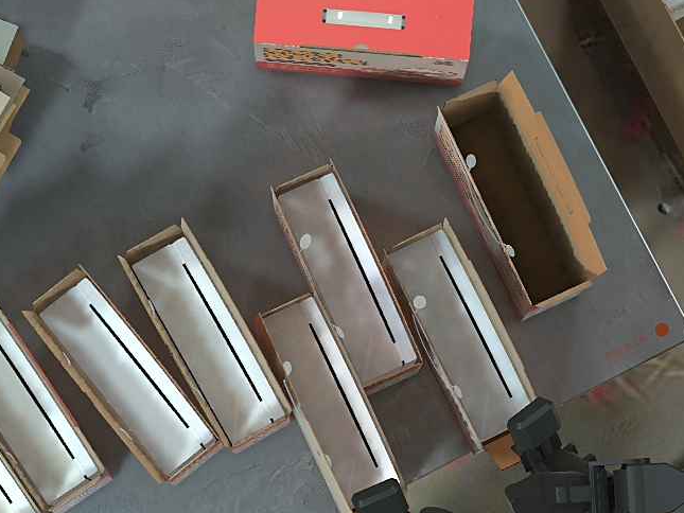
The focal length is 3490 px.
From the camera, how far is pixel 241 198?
15.351 ft

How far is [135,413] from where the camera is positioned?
14.569ft

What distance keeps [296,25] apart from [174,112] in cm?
29.0

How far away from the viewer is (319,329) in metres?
4.453

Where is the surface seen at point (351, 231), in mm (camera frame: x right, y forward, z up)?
(12, 4465, 32)

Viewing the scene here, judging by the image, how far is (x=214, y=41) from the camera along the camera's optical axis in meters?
4.699

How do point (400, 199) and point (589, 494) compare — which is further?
point (400, 199)

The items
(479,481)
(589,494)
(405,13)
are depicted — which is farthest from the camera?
(479,481)

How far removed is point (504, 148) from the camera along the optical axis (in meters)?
4.686

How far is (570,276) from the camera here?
15.272ft

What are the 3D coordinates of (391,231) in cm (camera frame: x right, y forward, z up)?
(6.7, 467.7, 3.3)

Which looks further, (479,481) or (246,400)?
(479,481)

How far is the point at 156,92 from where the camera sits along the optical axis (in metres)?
4.692

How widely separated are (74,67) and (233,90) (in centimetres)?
21.7

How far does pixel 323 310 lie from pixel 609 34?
1.295m

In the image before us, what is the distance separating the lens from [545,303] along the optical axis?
4.409 m

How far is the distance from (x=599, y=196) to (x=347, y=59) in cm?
40.4
